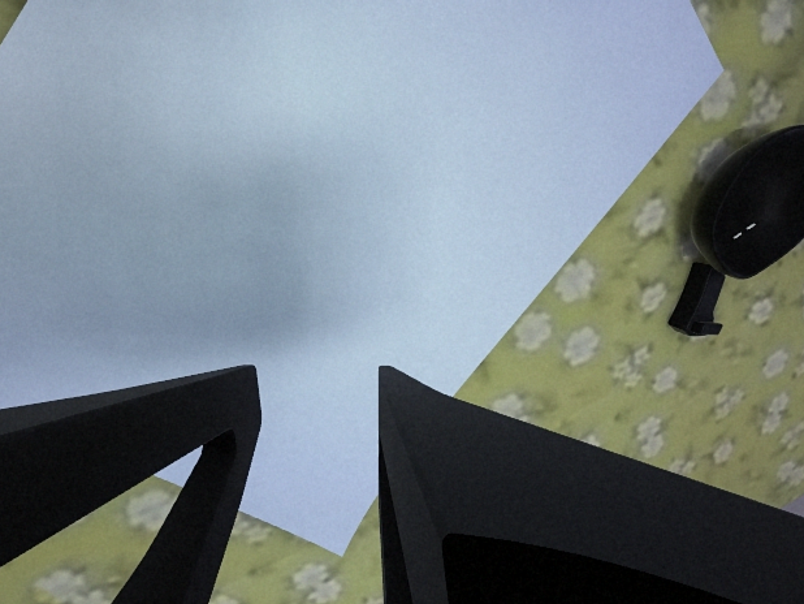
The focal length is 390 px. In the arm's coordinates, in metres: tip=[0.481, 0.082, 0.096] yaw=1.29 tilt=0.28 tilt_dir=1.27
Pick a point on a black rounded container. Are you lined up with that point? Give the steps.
Black rounded container: at (785, 197)
Spot straight below the gripper: (292, 289)
Gap right in the picture ≈ 0.259 m
Gap up in the picture ≈ 0.031 m
Picture right, in the arm's axes = (cos(yaw), sin(yaw)) = (cos(1.29), sin(1.29)) = (0.277, 0.961)
Picture up, in the arm's axes = (-sin(yaw), cos(yaw)) = (-0.961, 0.277)
Move = gap right × picture right + gap up × picture up = 0.259 × (0.277, 0.961) + 0.031 × (-0.961, 0.277) = (0.042, 0.257) m
Goal = tip + move = (0.481, 0.082) + (0.042, 0.257) = (0.523, 0.339) m
Distance to move = √(0.042² + 0.257²) = 0.260 m
Lined up (within 0.02 m)? 0.260 ≥ 0.02, so no
